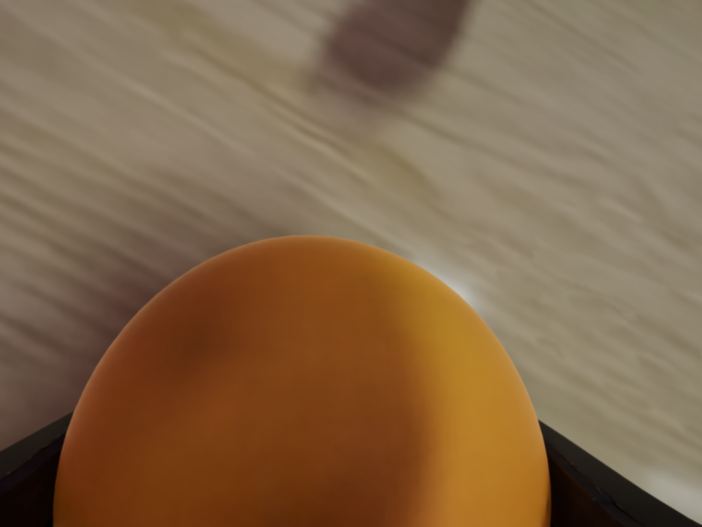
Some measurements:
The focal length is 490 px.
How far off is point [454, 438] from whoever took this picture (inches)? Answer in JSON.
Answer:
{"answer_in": 2.2}
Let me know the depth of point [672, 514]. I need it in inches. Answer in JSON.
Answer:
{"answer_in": 2.4}
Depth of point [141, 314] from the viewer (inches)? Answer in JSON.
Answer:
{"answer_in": 2.8}
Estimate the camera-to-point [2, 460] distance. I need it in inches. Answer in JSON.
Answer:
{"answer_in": 2.6}
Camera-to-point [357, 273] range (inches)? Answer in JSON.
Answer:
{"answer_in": 2.6}
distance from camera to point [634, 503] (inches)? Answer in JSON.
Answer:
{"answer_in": 2.5}
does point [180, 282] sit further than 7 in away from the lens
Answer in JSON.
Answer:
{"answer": false}
